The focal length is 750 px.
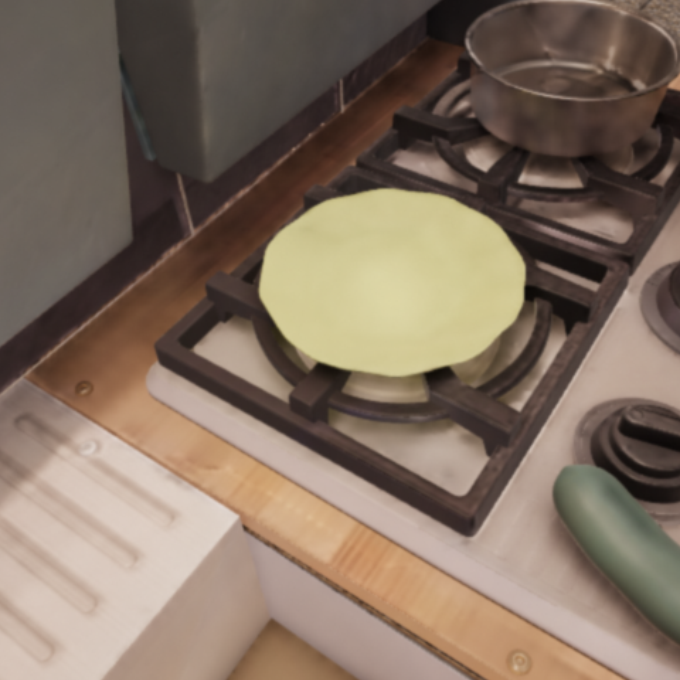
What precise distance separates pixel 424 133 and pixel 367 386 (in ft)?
0.495

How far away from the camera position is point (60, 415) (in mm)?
289

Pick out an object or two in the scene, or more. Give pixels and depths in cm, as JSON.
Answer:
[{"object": "green cucumber", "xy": [665, 581], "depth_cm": 19.9}, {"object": "yellow-green plate", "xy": [431, 278], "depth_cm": 27.8}]

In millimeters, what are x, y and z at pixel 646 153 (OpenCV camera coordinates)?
(149, -91, 364)

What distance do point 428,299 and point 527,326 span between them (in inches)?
1.89

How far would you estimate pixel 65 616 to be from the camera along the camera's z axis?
0.235 metres

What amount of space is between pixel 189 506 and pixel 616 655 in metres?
0.144

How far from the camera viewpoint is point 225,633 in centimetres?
29.0

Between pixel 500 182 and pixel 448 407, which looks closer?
pixel 448 407

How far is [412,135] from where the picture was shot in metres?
0.366

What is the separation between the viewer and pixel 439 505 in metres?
0.231

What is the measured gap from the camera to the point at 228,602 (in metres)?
0.279

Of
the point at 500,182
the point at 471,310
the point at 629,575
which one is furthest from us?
the point at 500,182

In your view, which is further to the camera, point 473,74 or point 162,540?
point 473,74

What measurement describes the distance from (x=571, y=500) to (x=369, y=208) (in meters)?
0.141

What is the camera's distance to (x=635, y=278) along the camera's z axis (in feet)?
1.010

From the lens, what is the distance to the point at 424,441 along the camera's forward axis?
0.260 m

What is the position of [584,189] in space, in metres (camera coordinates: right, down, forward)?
(0.107, -0.066, 0.326)
